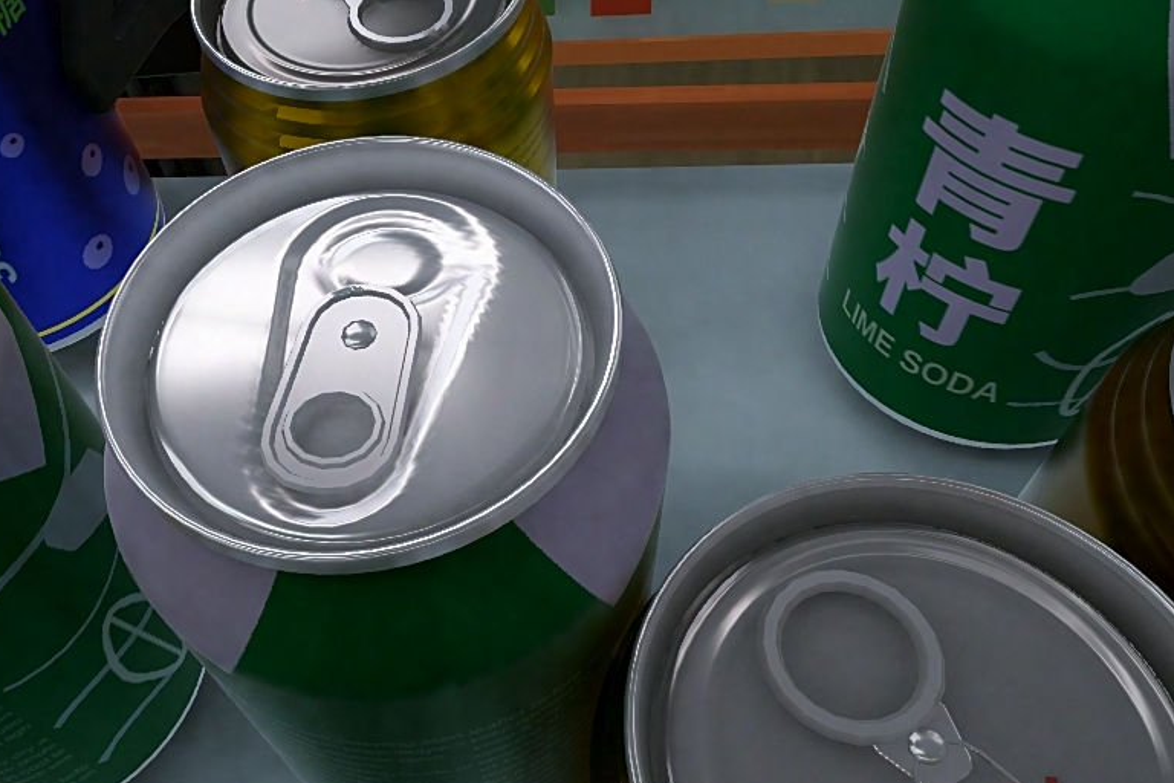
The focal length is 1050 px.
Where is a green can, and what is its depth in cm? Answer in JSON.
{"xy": [355, 572], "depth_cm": 9.3}
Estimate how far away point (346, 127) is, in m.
0.169
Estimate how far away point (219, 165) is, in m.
1.143
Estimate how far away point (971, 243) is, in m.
0.172
